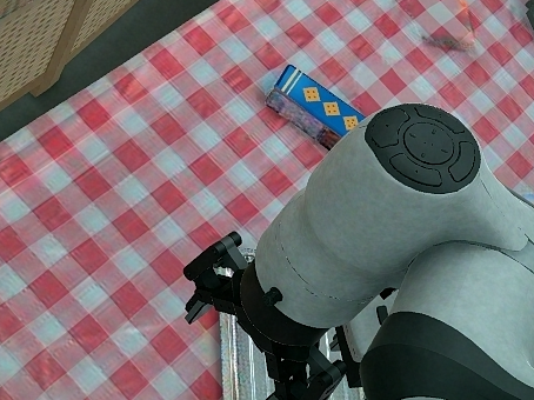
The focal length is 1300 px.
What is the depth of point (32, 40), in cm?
211.3
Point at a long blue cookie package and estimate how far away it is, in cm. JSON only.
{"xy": [312, 100], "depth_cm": 155.3}
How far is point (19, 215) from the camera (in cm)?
135.9
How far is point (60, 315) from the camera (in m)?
1.319
